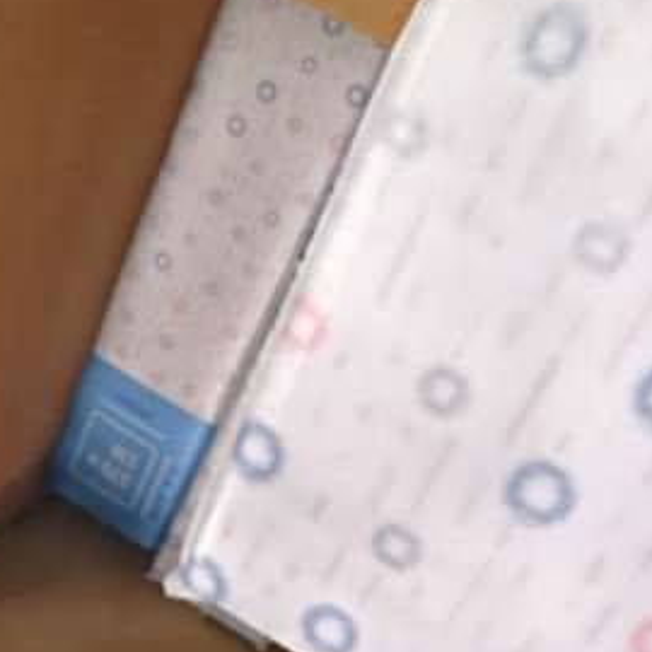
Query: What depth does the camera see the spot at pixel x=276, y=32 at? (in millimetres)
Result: approx. 448 mm
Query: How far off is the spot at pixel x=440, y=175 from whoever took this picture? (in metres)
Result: approx. 0.125 m
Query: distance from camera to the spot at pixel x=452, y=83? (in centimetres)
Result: approx. 12.3 cm
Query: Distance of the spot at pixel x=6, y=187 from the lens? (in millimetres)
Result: approx. 362 mm
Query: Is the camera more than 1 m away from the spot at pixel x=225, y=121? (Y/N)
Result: N
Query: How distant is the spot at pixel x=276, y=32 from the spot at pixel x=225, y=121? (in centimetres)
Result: approx. 4.6 cm
